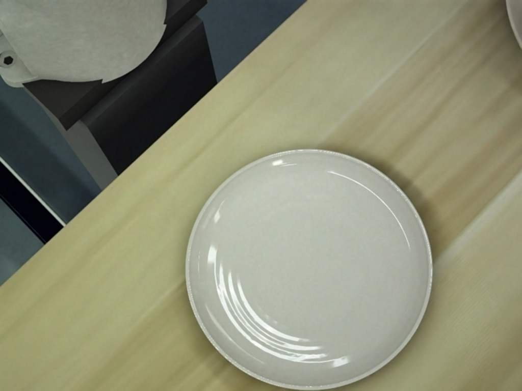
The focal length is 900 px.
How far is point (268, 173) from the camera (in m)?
0.733
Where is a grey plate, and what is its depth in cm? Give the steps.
Pixel: (331, 247)
Edge pixels: (185, 269), (432, 269)
Size in pixels = 432 − 185 = 247 px
True size ≈ 19.3 cm
Depth = focal length × true size ÷ size in pixels = 900 × 19.3 ÷ 247 = 70.3 cm
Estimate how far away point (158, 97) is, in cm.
84.2
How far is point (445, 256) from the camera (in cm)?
72.2
